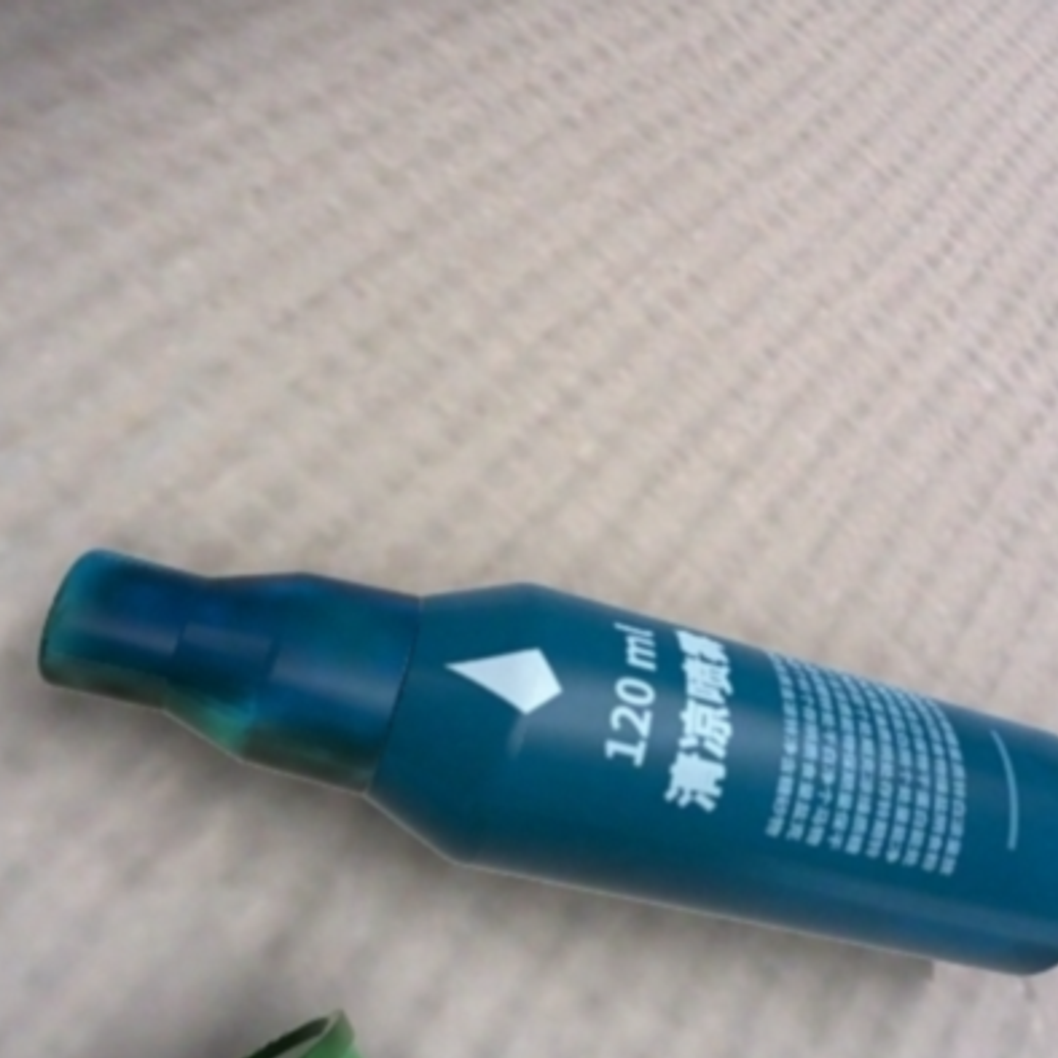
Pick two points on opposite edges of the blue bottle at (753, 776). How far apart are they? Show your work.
Real size ≈ 3.9 cm
Edges: (714, 915), (788, 655)
Apparent size = √((788 - 714)² + (915 - 655)²) = 270 px
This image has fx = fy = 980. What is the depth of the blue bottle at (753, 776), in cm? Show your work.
Depth = focal length · real size / apparent size = 980 · 3.9 / 270 = 14.2 cm
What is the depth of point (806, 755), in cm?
13.9
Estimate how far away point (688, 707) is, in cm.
13.5
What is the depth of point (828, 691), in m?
0.149
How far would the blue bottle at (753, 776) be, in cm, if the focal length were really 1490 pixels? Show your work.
Depth = focal length · real size / apparent size = 1490 · 3.9 / 270 = 21.5 cm
